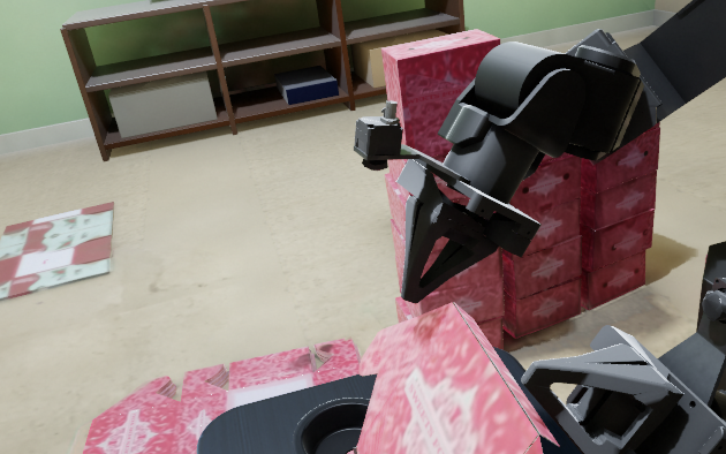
How much distance separates the camera from the red box located at x=643, y=186?
(A) 231 centimeters
(B) 113 centimeters
(C) 472 centimeters
(D) 55 centimeters
(B)
Of the surface at x=470, y=410 and the surface at x=154, y=410, which sits deeper in the scene?
(A) the surface at x=470, y=410
(B) the surface at x=154, y=410
(B)
Tell me by how much the surface at x=436, y=93 is farther from the camera than the surface at x=416, y=423.
(A) 39 centimeters
(B) 25 centimeters
(A)
How far is the surface at x=178, y=416 from me, looking through this camera?
(A) 51 centimeters
(B) 25 centimeters
(C) 209 centimeters
(D) 104 centimeters
(D)
distance from camera to the surface at x=444, y=274?
(A) 50 centimeters
(B) 30 centimeters
(A)
Along the viewing direction, how far away is the surface at x=392, y=354?
(A) 240 centimeters
(B) 53 centimeters
(C) 113 centimeters
(B)
